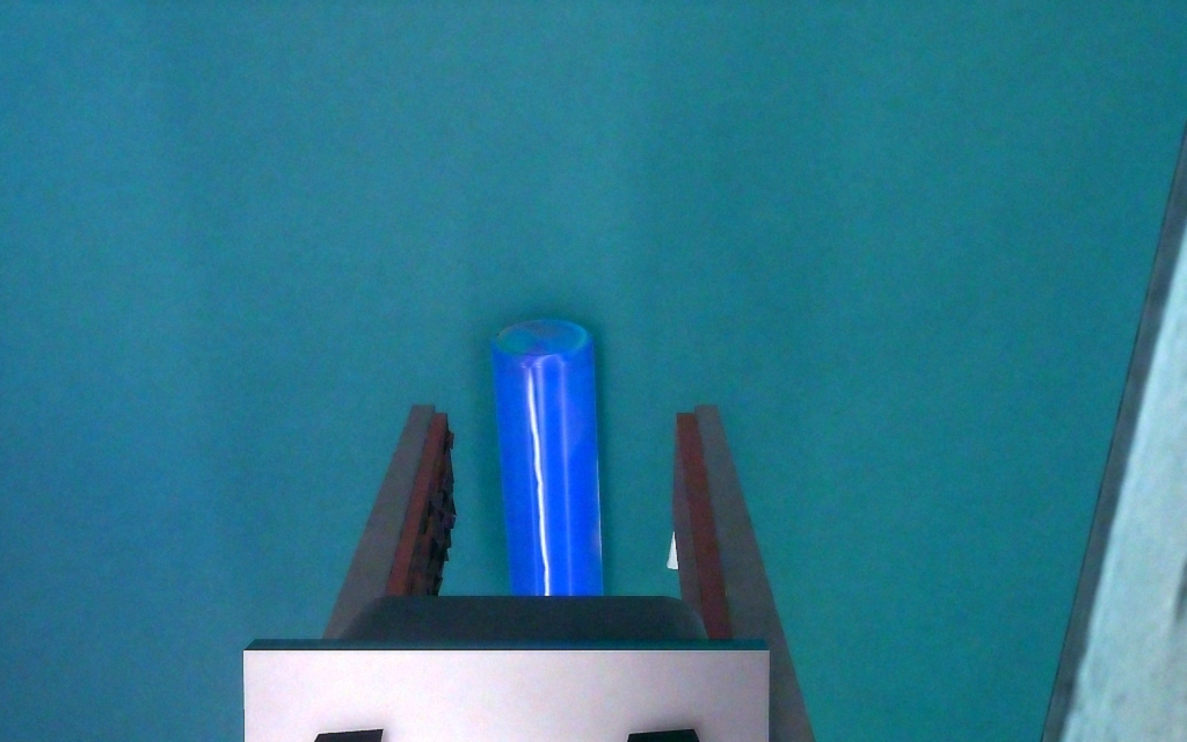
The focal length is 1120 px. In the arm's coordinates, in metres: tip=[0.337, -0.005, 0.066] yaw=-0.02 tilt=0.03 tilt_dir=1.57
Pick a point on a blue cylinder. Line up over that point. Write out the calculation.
Blue cylinder: at (538, 430)
Spot straight below the gripper: (567, 409)
Gap right in the picture ≈ -0.005 m
Gap up in the picture ≈ -0.003 m
Picture right, in the arm's axes = (cos(yaw), sin(yaw)) = (cos(-0.02), sin(-0.02)) = (1.000, -0.020)
Picture up, in the arm's axes = (-sin(yaw), cos(yaw)) = (0.020, 1.000)
Move = gap right × picture right + gap up × picture up = -0.005 × (1.000, -0.020) + (-0.003) × (0.020, 1.000) = (-0.005, -0.003) m
Target = tip + move = (0.337, -0.005) + (-0.005, -0.003) = (0.332, -0.008) m
Distance to move = √((-0.005)² + (-0.003)²) = 0.006 m
Lined up already (within 0.02 m)? 0.006 < 0.02, so yes
